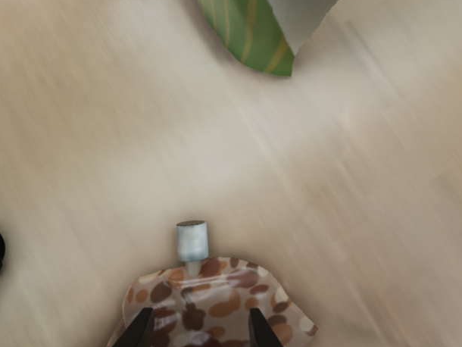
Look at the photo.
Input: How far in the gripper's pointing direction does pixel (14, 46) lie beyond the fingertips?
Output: 11.6 cm
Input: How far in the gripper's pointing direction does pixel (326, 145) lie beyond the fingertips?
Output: 8.4 cm
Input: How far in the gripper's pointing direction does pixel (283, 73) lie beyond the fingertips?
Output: 10.2 cm
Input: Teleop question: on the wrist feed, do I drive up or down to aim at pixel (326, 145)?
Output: up
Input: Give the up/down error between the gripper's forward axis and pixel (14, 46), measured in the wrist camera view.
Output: up: 12.2 cm
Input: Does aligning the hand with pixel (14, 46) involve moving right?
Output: no
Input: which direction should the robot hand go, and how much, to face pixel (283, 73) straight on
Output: right: 5.4 cm, then up: 10.4 cm
